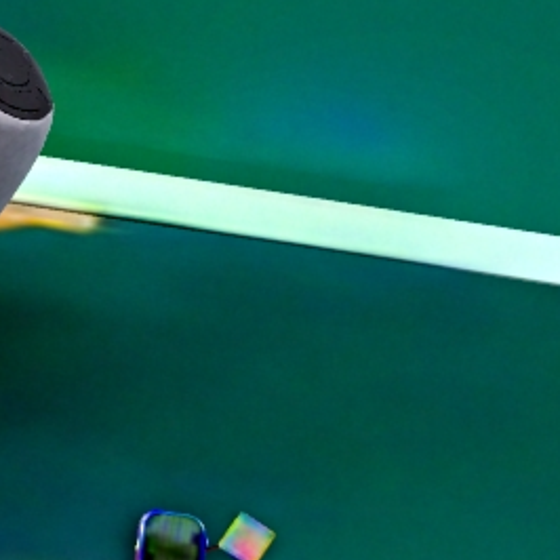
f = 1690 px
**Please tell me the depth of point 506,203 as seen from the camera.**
127 cm

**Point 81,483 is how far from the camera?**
105 cm

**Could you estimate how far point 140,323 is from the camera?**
113 cm

